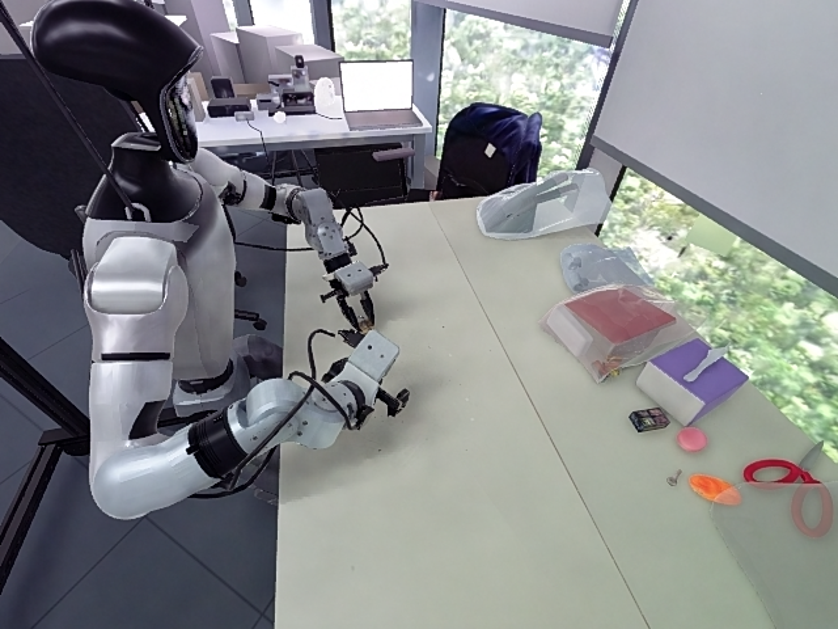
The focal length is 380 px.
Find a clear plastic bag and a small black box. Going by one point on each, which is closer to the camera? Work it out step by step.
Clear plastic bag: pixel (555, 194), depth ≈ 96.5 cm
Small black box: pixel (647, 419), depth ≈ 59.9 cm
Comparison: 59.9 < 96.5
Closer to the camera: small black box
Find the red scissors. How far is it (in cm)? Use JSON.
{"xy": [756, 465], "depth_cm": 55.7}
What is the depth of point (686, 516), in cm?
51.4
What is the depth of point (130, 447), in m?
0.363
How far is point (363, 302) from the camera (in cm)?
70.0
